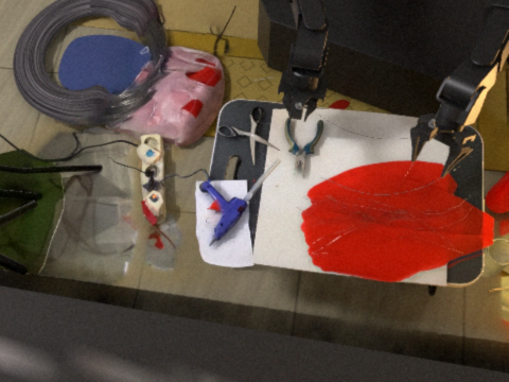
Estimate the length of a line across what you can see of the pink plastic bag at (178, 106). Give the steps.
True size ≈ 21.6 cm
Edge pixels: (149, 83), (207, 128)
Size in pixels = sqrt((207 - 149)^2 + (128 - 83)^2) = 73 px
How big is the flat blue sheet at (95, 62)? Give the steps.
True size ≈ 25.3 cm
Edge pixels: (61, 58), (143, 68)
Size in pixels = sqrt((143 - 61)^2 + (68 - 58)^2) = 83 px
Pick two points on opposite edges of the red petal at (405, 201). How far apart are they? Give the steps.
True size ≈ 33.9 cm
Edge pixels: (319, 194), (476, 208)
Size in pixels = sqrt((476 - 319)^2 + (208 - 194)^2) = 158 px
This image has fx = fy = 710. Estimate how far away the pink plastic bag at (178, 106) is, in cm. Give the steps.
Distance from the camera = focal length * true size / size in pixels = 710 * 21.6 / 73 = 210.1 cm
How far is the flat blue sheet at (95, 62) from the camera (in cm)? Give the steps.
Distance from the camera = focal length * true size / size in pixels = 710 * 25.3 / 83 = 216.4 cm
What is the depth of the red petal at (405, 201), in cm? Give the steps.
Distance from the camera = focal length * true size / size in pixels = 710 * 33.9 / 158 = 152.3 cm
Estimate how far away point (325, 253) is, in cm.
152.3
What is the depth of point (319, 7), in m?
1.459
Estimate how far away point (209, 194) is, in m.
1.622
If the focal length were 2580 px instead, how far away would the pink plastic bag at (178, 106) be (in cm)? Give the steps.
Distance from the camera = focal length * true size / size in pixels = 2580 * 21.6 / 73 = 763.4 cm
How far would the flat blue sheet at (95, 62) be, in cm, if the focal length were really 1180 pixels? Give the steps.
Distance from the camera = focal length * true size / size in pixels = 1180 * 25.3 / 83 = 359.7 cm
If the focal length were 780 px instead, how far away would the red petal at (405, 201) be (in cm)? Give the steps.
Distance from the camera = focal length * true size / size in pixels = 780 * 33.9 / 158 = 167.4 cm
